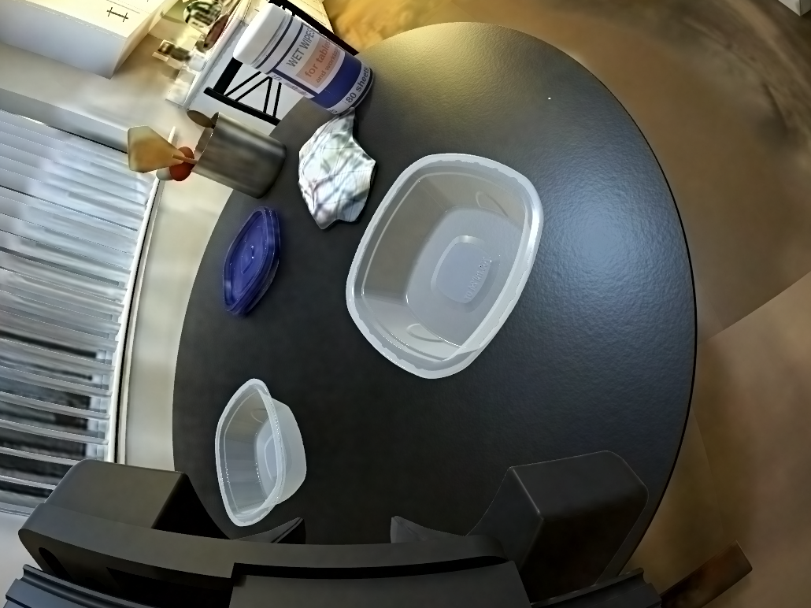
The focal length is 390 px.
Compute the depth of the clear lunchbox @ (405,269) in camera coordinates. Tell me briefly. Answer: About 0.386 meters.
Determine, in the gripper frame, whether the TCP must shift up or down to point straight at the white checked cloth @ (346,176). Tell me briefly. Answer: Move the gripper up.
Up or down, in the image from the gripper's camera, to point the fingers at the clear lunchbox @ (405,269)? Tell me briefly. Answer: The gripper should go up.
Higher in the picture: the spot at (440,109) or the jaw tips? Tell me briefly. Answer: The spot at (440,109) is higher in the picture.
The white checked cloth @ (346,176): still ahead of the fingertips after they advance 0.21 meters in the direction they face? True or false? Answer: True
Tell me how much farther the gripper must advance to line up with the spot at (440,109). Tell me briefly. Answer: I'd say 0.364 meters.
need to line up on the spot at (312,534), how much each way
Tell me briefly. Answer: That's 0.039 meters left and 0.251 meters down.
